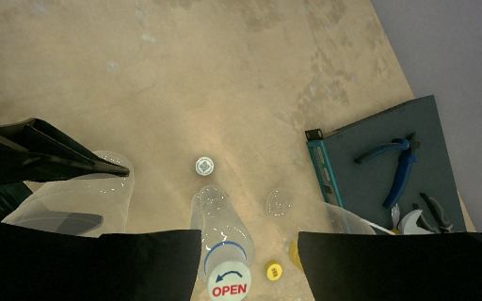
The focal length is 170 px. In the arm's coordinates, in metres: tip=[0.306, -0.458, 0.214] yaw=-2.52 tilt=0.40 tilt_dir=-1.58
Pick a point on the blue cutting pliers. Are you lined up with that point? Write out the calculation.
Blue cutting pliers: pixel (405, 166)
Going straight down, the gripper lands at: (213, 172)
Gap right in the image ≈ 0.344 m
Gap up in the image ≈ 0.007 m
Image right, in the arm's axes = (cos(yaw), sin(yaw)) = (cos(-2.52), sin(-2.52)) = (-0.813, -0.582)
Image up, in the arm's axes = (-sin(yaw), cos(yaw)) = (0.582, -0.813)
Move = gap right * image right + gap up * image up = 0.344 * (-0.813, -0.582) + 0.007 * (0.582, -0.813) = (-0.276, -0.206) m
Target = tip + move = (0.306, -0.458) + (-0.276, -0.206) = (0.030, -0.664) m
Distance to move = sqrt((-0.276)^2 + (-0.206)^2) = 0.344 m
Lined up (within 0.02 m)? 0.344 >= 0.02, so no
